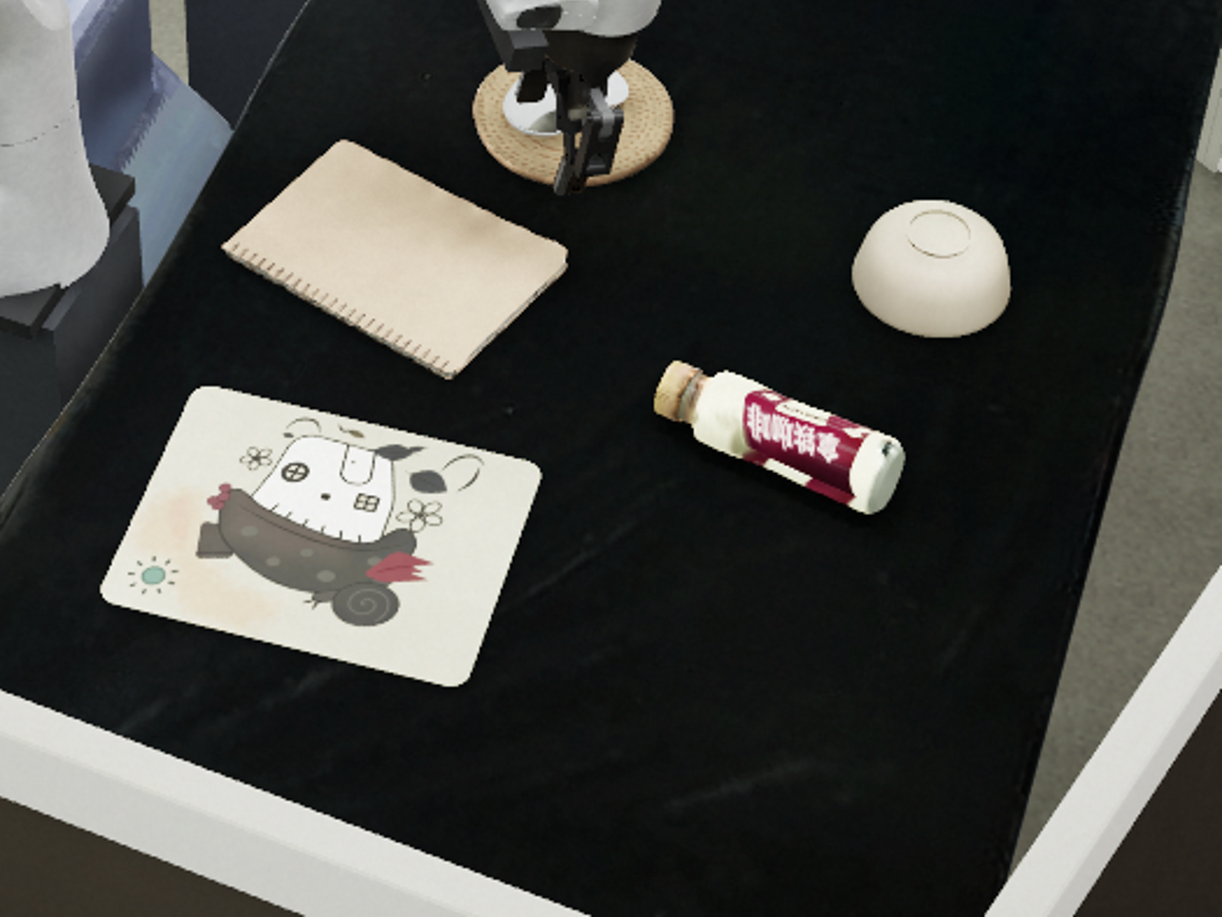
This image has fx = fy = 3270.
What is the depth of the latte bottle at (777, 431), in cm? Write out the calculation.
True span ≈ 16.0 cm
Edges: (684, 391), (895, 483)
Apparent span = √((895 - 684)² + (483 - 391)²) = 230 px
Distance from the camera = focal length × true span / apparent span = 3270 × 16.0 / 230 = 227.5 cm
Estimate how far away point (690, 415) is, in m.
2.306
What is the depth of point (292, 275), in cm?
242.4
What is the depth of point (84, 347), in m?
2.463
